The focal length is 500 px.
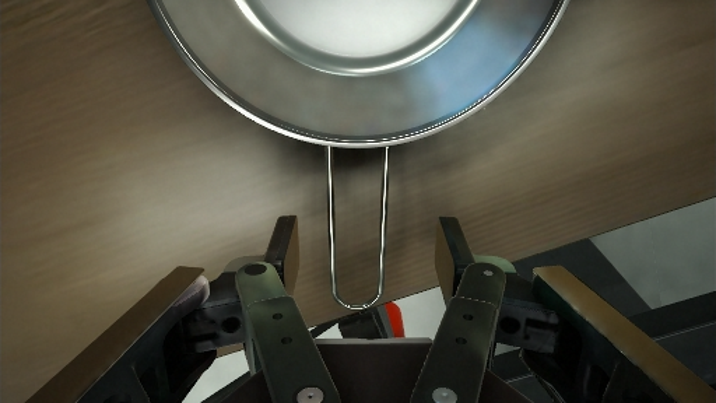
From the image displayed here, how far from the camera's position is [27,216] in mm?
211

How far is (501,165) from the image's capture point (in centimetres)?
20.1

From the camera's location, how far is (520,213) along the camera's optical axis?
0.686 ft

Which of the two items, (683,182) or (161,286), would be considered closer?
(161,286)

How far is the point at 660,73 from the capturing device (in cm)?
18.5

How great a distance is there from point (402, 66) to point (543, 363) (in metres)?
0.11

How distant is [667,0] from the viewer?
0.17 m

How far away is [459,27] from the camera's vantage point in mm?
177

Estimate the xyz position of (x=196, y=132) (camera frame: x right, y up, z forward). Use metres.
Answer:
(-0.063, 0.027, 0.196)

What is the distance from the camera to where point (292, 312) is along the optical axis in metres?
0.12

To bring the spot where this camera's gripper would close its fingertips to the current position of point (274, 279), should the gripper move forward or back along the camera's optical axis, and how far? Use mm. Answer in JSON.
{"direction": "back", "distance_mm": 55}

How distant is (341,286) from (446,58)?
107 mm

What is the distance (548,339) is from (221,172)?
0.14 m

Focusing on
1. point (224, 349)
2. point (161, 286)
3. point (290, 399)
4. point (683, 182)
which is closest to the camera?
point (290, 399)

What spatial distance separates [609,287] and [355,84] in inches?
10.78

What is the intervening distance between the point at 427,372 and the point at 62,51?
17.3 cm

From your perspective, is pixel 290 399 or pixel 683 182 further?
pixel 683 182

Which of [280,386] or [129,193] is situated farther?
[129,193]

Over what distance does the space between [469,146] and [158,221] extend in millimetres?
132

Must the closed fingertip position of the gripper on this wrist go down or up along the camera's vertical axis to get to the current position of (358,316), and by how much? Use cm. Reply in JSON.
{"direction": "down", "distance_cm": 4.5}

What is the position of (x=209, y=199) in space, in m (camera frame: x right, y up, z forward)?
(-0.062, 0.001, 0.208)

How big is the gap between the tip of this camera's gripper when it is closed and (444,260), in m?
0.04

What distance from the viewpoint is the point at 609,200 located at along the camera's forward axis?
20.6 centimetres

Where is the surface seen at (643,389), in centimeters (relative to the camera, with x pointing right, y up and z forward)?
(5.7, -3.8, 10.1)

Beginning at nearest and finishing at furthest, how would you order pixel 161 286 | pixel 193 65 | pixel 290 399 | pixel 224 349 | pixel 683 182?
pixel 290 399, pixel 161 286, pixel 193 65, pixel 683 182, pixel 224 349

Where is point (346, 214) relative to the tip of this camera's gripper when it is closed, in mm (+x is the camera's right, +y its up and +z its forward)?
(-8, 9, 15)

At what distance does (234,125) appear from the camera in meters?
0.20
